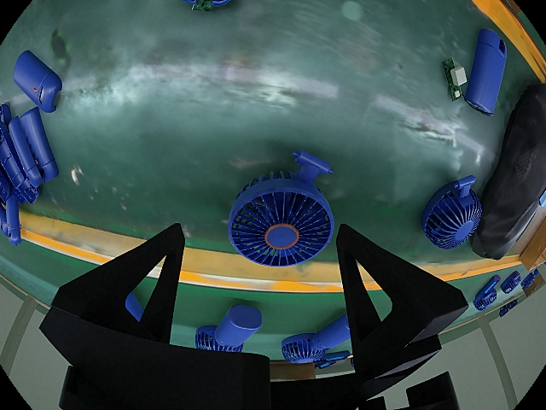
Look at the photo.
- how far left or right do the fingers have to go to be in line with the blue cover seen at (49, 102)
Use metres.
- 0.210m left
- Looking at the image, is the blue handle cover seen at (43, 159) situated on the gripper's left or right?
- left
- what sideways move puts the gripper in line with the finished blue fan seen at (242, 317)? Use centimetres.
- 2.8cm left
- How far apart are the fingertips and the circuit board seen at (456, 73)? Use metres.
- 0.209m
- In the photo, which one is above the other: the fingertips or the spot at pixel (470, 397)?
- the fingertips
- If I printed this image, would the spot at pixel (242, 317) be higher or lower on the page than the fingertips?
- lower
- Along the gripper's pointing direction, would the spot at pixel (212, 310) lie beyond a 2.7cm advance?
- yes
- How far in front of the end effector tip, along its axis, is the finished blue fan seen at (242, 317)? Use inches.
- 1.0in
